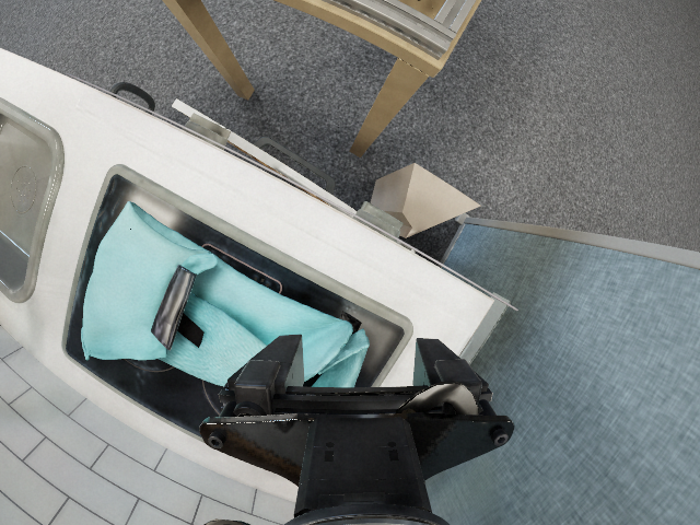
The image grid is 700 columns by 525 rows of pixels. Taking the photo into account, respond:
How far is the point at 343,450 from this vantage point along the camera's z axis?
0.248 feet

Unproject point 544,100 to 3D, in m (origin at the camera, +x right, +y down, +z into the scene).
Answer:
(0.541, -0.453, 0.748)

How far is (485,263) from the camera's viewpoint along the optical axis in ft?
1.95

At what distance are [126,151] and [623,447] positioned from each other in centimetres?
48.5

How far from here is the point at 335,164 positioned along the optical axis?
0.74 meters

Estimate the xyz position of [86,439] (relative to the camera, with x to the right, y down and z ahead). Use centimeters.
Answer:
(-23.6, 15.8, 20.5)

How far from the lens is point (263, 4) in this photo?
65.1 centimetres

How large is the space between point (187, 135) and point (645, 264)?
446 millimetres

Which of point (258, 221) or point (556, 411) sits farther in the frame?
point (556, 411)

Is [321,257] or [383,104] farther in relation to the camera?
[383,104]

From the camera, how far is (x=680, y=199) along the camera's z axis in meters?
0.85

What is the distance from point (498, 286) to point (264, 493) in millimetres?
457

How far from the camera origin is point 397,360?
0.851 ft

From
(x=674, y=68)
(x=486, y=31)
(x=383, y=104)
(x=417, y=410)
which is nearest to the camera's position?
(x=417, y=410)

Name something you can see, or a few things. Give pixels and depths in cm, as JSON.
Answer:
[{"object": "teal cloth", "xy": [136, 278], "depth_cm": 20.5}]

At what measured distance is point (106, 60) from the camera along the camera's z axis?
0.63 metres

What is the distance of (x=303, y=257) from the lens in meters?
0.24

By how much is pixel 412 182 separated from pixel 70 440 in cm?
48.6
